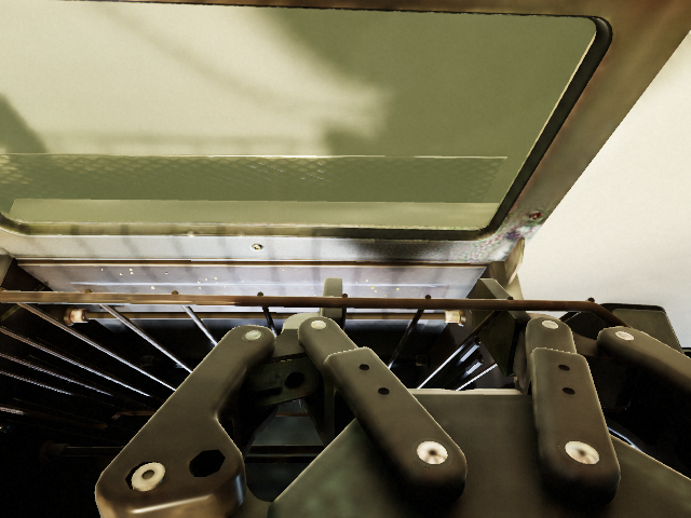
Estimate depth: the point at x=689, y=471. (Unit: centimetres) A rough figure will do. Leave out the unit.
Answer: 10
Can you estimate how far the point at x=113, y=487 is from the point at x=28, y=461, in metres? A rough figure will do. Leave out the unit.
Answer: 0.30
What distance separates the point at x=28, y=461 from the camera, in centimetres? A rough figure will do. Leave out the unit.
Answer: 29
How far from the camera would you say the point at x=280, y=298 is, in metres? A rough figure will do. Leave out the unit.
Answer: 0.13
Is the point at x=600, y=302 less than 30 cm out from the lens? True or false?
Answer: false
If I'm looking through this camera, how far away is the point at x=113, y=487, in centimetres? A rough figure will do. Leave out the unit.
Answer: 7
